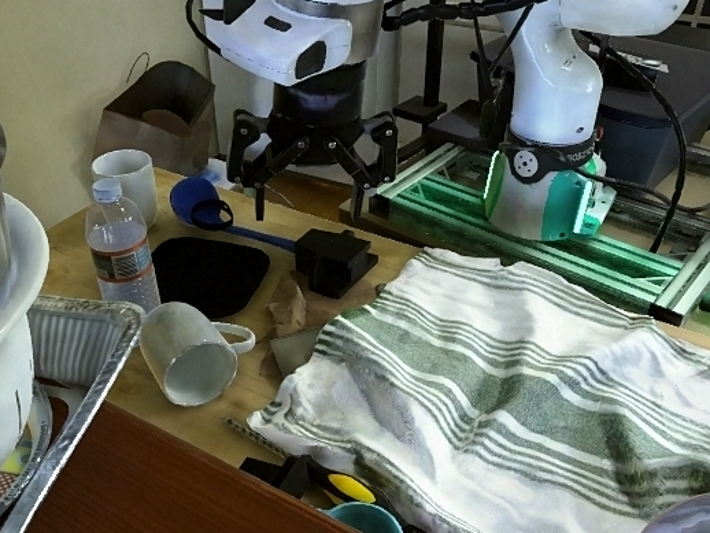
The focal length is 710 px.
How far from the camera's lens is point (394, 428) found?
0.681 metres

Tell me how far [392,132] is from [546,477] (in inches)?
13.53

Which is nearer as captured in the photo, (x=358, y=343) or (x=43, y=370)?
(x=43, y=370)

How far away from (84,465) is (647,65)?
1.049 meters

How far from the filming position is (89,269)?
939 mm

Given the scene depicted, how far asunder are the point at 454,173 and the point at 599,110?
0.271 meters

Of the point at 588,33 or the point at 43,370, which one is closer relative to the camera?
the point at 43,370

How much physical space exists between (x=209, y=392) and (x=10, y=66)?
1919 mm

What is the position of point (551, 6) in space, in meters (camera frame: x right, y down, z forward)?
(0.235, -0.312, 0.894)

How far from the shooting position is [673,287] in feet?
3.180

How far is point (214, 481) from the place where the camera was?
1.512ft

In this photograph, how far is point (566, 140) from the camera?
3.199ft

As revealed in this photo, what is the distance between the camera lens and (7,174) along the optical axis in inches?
91.44

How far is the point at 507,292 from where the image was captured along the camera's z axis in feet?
2.916

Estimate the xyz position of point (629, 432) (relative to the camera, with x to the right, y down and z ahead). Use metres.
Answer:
(0.259, 0.157, 0.681)

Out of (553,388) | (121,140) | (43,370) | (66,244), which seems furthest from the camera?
(121,140)

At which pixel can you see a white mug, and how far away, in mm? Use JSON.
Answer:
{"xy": [169, 351], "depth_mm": 693}

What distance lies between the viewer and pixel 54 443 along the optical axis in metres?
0.484
